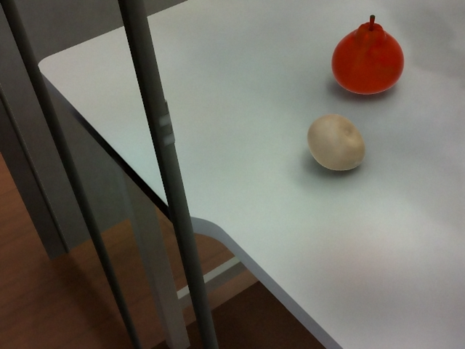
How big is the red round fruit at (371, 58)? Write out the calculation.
Physical size ≈ 8.3 cm
Edge pixels: (340, 84), (395, 39)
Size in pixels = sqrt((395 - 340)^2 + (84 - 39)^2) = 71 px
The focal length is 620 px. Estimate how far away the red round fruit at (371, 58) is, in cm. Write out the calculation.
Distance from the camera = focal length * physical size / size in pixels = 620 * 8.3 / 71 = 72.5 cm
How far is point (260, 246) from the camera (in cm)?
59.3
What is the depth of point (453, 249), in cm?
56.8
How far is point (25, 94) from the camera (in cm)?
133.3
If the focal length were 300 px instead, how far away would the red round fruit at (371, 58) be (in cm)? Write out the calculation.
Distance from the camera = focal length * physical size / size in pixels = 300 * 8.3 / 71 = 35.1 cm
